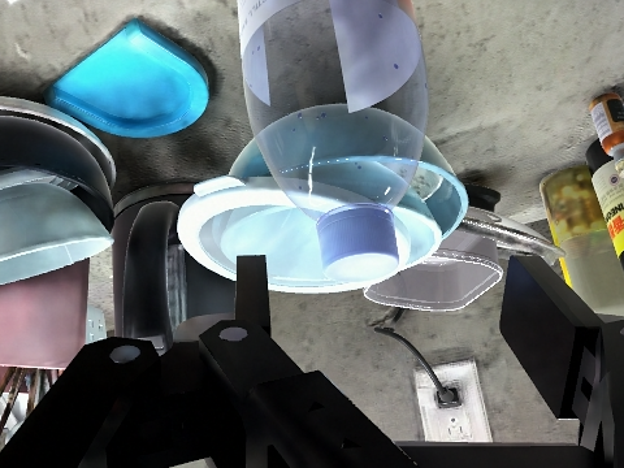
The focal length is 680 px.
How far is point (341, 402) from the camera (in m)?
0.095
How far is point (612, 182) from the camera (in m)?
0.635
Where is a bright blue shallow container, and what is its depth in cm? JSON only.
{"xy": [129, 79], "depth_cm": 53.0}
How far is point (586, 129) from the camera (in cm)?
64.7
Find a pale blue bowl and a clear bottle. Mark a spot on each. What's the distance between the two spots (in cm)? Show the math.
Pale blue bowl: pixel (52, 228), depth ≈ 50.7 cm
Clear bottle: pixel (356, 128), depth ≈ 25.4 cm
Gap across the image ≈ 19.7 cm
Depth gap = 50.7 - 25.4 = 25.3 cm
Straight-line distance = √(gap across the image² + depth gap²) = √(19.7² + 25.3²) = 32.1 cm
